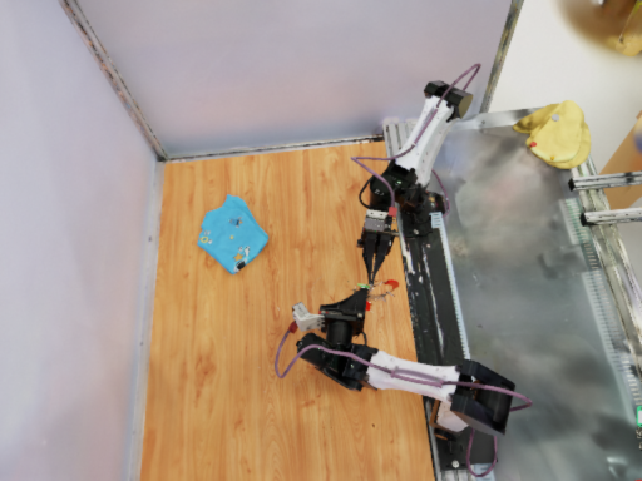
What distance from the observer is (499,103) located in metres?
2.616

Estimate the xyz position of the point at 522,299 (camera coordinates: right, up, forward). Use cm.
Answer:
(53.3, -15.8, 138.0)

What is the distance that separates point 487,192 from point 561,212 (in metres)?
0.210

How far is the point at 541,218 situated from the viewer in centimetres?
148.0

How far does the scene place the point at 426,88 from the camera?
1.209 metres

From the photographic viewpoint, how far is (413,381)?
0.913 m

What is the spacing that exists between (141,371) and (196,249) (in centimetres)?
36.7

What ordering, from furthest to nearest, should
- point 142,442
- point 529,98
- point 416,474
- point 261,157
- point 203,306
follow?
point 529,98, point 261,157, point 203,306, point 142,442, point 416,474

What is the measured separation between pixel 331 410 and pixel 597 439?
0.627 meters

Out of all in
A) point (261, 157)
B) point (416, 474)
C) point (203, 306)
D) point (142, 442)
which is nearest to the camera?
point (416, 474)

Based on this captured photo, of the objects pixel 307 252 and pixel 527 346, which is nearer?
pixel 527 346

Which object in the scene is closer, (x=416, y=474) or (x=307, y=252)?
(x=416, y=474)

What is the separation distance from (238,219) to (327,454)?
690 mm

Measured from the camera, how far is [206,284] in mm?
1473

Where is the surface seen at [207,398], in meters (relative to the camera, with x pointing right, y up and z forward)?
(-0.290, -0.406, 1.333)

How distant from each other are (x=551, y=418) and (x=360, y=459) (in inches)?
18.34

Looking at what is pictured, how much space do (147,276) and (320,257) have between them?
508mm

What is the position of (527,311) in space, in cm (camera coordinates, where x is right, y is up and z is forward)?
(54.1, -18.6, 136.5)

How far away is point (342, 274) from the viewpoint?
1.454m

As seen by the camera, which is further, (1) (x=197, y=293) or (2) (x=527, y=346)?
(1) (x=197, y=293)

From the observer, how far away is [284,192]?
1588 mm

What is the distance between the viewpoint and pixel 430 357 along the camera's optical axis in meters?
1.333

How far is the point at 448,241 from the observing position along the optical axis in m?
1.472
